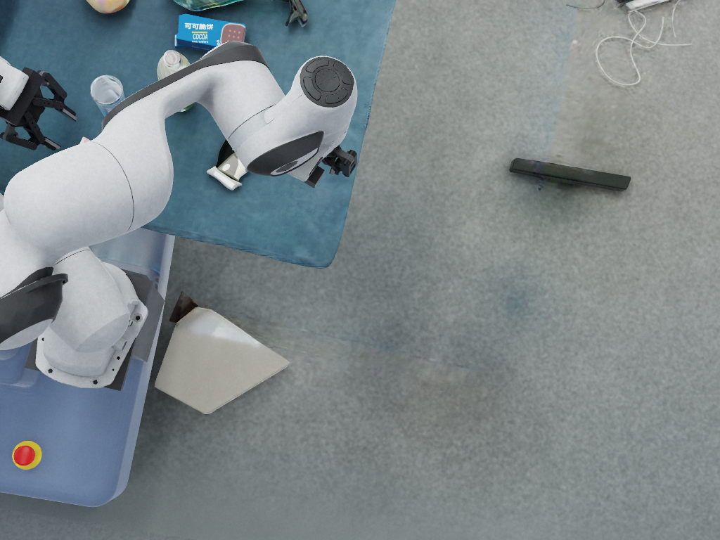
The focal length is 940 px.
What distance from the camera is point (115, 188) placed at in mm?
1010

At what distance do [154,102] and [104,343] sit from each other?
39.0cm

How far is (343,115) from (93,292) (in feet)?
1.41

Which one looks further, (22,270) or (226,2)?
(226,2)

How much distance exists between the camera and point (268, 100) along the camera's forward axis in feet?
3.94

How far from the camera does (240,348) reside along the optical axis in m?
2.33

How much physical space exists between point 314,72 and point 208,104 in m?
0.15

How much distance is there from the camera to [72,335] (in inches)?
51.60

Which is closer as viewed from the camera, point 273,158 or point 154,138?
point 154,138

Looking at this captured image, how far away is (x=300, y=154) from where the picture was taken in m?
1.21

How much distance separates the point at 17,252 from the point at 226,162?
778mm

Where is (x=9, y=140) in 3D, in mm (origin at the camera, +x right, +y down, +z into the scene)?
(-589, -217, 1585)

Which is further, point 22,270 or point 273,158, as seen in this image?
point 273,158

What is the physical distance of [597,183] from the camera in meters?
2.57

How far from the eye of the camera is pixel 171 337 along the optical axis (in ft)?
7.59

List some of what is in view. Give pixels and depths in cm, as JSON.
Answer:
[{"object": "dark beam", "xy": [578, 174], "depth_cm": 256.5}, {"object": "blue cookie box", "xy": [188, 33], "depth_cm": 175.3}]

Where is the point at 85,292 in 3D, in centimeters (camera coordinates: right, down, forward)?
(-38.0, 3.1, 130.7)

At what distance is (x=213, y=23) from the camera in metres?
1.76
